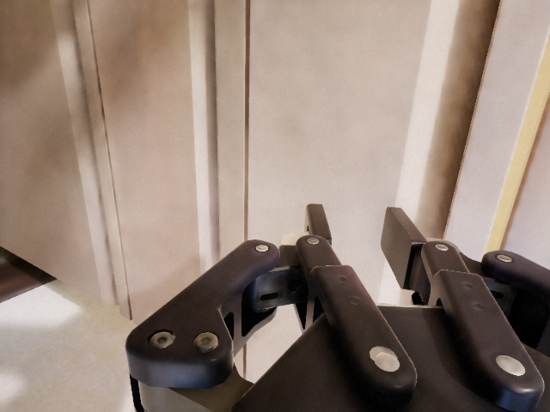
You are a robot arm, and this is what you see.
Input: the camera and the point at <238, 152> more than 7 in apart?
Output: yep
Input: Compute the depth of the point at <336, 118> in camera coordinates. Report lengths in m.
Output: ~0.189 m
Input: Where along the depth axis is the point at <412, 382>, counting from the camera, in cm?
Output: ~6.6 cm
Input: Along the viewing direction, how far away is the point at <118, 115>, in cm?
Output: ~28.4 cm
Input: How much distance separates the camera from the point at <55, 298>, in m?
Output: ~0.541 m
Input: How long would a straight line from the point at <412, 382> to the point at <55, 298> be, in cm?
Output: ~60.4 cm
